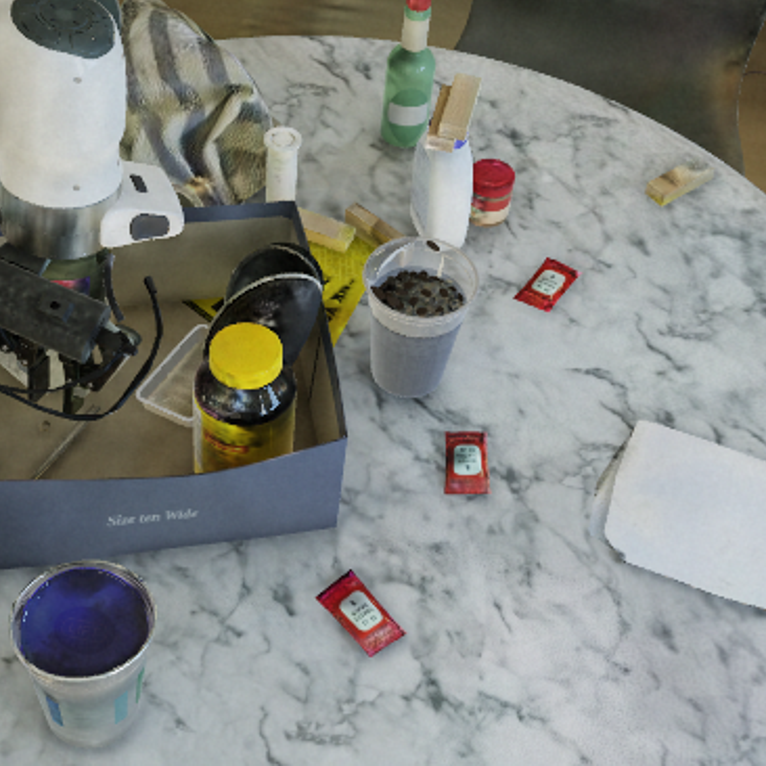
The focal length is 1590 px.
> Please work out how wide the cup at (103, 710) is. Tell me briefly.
0.3 ft
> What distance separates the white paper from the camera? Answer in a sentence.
It's roughly 4.4 ft from the lens.
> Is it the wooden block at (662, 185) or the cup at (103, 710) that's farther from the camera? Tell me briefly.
The wooden block, I'd say.
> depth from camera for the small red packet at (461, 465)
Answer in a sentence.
The small red packet at (461, 465) sits about 4.4 ft away.
